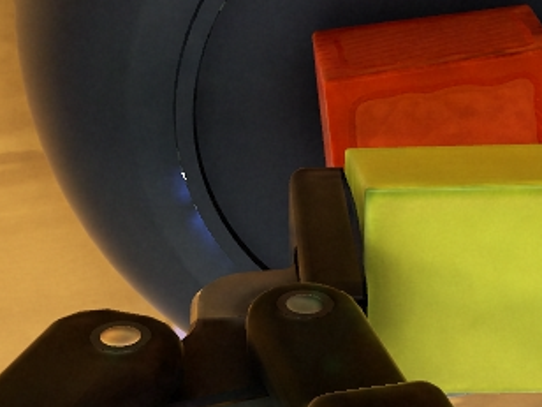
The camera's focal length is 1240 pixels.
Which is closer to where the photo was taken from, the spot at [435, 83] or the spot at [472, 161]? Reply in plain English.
The spot at [472, 161] is in front.

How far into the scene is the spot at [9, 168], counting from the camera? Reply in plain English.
It's 297 millimeters away.

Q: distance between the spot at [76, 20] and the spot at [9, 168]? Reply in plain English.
Estimated: 81 millimeters.

